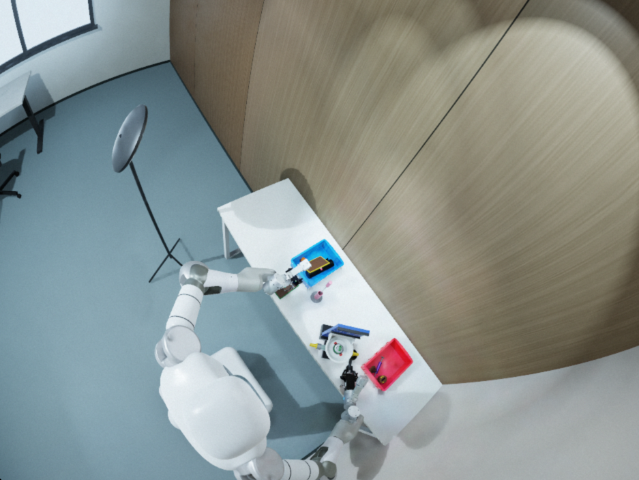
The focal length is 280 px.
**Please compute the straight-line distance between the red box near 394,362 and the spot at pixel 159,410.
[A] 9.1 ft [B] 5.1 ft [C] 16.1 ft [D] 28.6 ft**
B

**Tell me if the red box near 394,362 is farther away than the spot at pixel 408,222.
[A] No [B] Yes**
B

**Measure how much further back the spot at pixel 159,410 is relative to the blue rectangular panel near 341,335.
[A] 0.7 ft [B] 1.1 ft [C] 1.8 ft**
A

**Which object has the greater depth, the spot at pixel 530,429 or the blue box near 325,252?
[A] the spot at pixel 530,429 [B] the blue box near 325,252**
B

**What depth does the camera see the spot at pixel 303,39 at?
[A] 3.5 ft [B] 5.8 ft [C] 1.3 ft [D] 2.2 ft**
A

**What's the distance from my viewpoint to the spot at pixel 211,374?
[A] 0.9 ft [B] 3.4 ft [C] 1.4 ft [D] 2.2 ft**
D

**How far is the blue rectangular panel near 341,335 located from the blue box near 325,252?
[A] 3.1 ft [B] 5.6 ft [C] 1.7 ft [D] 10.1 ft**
C

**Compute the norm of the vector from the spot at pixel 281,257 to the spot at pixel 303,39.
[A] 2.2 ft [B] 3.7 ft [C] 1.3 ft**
B

